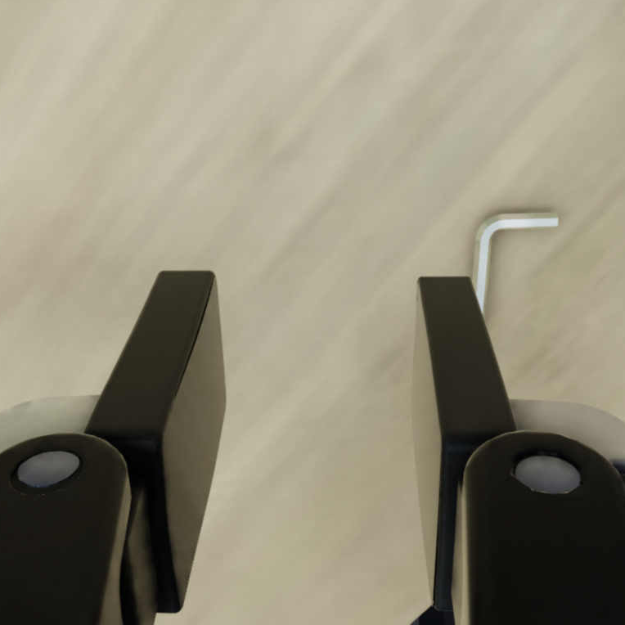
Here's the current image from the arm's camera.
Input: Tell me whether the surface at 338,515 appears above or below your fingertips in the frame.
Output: In the frame, the surface at 338,515 is below the fingertips.
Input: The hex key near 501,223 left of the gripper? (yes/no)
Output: no
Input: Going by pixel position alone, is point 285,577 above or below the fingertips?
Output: In the shot, point 285,577 is below the fingertips.
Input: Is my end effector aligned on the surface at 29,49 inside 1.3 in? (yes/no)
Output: no
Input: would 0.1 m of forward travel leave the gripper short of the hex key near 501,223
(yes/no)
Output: no
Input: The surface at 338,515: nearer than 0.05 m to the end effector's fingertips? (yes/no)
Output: no
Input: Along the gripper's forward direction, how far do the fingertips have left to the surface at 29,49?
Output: Around 0.065 m forward.
